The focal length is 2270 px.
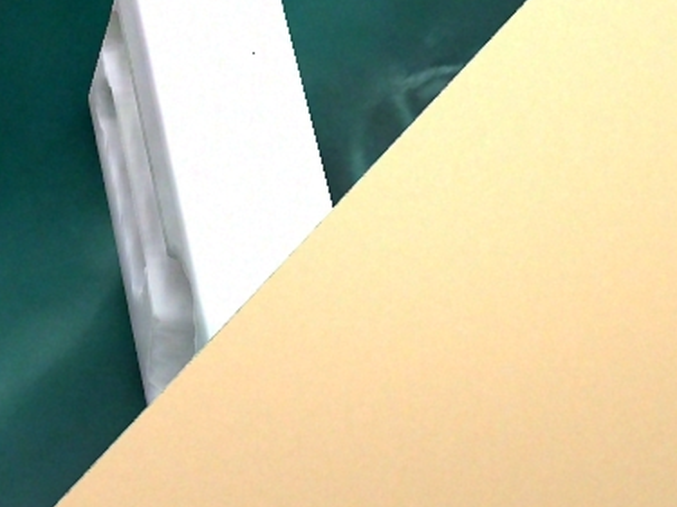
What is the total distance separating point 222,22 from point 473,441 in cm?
53.9

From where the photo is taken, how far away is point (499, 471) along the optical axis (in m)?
0.321

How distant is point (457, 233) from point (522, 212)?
12mm

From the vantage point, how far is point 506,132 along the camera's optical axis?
35.4 centimetres

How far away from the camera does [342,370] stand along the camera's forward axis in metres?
0.324

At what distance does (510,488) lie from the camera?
320 millimetres

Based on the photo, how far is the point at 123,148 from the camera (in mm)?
878

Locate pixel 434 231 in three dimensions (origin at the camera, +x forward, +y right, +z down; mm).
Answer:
(341, 14, -3)

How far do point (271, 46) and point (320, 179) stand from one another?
60mm

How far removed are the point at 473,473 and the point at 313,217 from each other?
1.612 feet

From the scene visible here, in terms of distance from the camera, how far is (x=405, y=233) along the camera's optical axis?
339 millimetres

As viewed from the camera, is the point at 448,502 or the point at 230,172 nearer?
the point at 448,502

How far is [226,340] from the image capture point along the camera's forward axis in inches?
12.66

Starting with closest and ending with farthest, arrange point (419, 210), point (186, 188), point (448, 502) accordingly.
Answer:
point (448, 502) → point (419, 210) → point (186, 188)

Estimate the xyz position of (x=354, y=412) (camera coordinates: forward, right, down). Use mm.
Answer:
(320, 2, 22)

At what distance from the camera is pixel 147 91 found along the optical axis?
0.837 metres

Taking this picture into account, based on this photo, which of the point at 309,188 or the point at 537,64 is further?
the point at 309,188

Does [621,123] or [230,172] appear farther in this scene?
[230,172]

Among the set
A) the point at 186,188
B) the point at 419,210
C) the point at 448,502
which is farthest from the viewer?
the point at 186,188

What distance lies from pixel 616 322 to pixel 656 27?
2.34 inches

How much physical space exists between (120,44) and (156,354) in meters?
0.131

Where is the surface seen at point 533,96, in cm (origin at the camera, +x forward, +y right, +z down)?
(36.0, 3.1, -2.5)

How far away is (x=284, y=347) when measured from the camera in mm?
323
